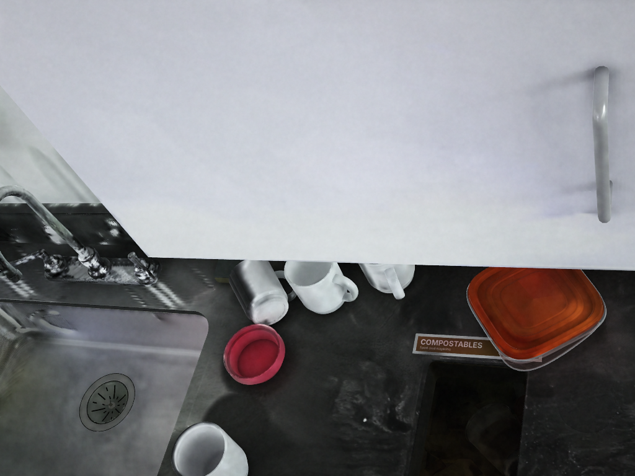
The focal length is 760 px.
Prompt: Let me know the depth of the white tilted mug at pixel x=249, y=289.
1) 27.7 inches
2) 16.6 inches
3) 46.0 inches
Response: 3

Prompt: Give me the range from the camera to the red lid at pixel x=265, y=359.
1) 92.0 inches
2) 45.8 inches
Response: 2

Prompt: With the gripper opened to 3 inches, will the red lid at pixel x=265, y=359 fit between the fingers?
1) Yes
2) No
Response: 2

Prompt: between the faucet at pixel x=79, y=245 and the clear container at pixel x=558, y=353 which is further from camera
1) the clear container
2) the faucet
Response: 2

